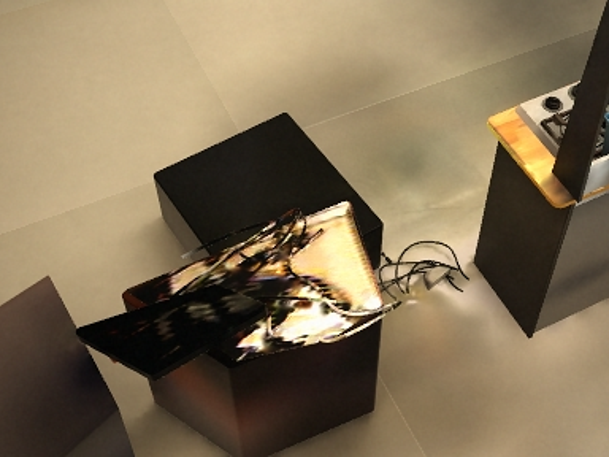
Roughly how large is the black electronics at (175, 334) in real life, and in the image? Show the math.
Real size ≈ 32.0 cm
Opposite edges: (108, 356), (266, 306)
Size in pixels = √((266 − 108)² + (356 − 306)²) = 166 px
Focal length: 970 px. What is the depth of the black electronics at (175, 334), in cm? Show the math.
Distance = focal length × real size / size in pixels = 970 × 32.0 / 166 = 187.0 cm
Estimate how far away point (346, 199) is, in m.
2.52
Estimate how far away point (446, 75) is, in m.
3.08
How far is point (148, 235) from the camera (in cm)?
268.2
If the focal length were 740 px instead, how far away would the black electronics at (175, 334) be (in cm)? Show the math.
Distance = focal length × real size / size in pixels = 740 × 32.0 / 166 = 142.7 cm
